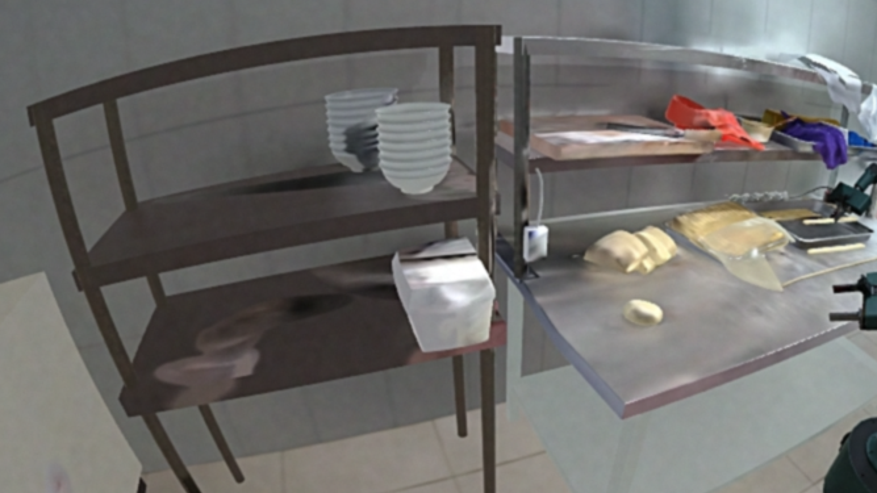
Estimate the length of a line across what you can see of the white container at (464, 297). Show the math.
Real span ≈ 17.8 cm
Edges: (403, 305), (491, 283)
Span in pixels = √((491 - 403)² + (305 - 283)²) = 91 px
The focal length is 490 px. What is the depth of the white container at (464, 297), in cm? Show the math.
Depth = focal length · real span / span in pixels = 490 · 17.8 / 91 = 95.8 cm
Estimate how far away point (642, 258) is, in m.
1.248
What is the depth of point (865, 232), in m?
1.547
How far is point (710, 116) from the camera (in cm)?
125.1
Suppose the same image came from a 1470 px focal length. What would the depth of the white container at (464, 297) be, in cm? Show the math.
Depth = focal length · real span / span in pixels = 1470 · 17.8 / 91 = 287.5 cm
